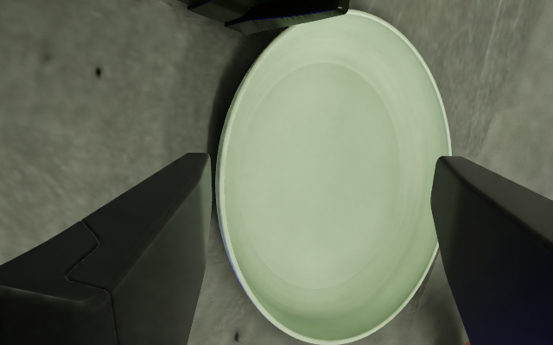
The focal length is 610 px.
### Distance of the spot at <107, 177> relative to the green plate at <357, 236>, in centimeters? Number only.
17.6

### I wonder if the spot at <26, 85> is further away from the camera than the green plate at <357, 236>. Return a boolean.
false

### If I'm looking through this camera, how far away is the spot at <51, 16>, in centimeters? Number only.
26.8

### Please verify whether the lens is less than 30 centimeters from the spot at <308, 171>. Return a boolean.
false

